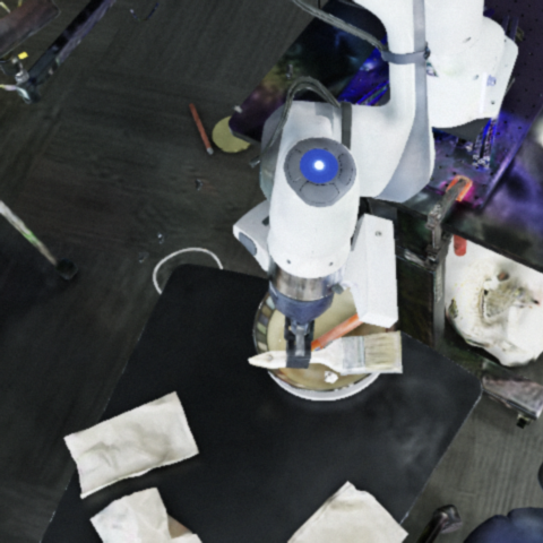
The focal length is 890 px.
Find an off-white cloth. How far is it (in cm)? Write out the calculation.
Position in the image: (122, 444)
Edge pixels: (77, 464), (187, 422)
Size in pixels = √((187 − 77)² + (464 − 422)²) = 118 px
Physical size ≈ 15.7 cm
Distance from the camera = focal length × physical size ÷ size in pixels = 890 × 15.7 ÷ 118 = 118.4 cm
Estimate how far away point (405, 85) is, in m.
0.890
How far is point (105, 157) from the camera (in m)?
2.435
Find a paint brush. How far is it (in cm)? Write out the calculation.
Position in the image: (380, 356)
Edge pixels: (354, 336), (356, 374)
Size in pixels = √((356 − 354)² + (374 − 336)²) = 38 px
Physical size ≈ 5.4 cm
Distance from the camera = focal length × physical size ÷ size in pixels = 890 × 5.4 ÷ 38 = 126.5 cm
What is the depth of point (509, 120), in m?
1.421
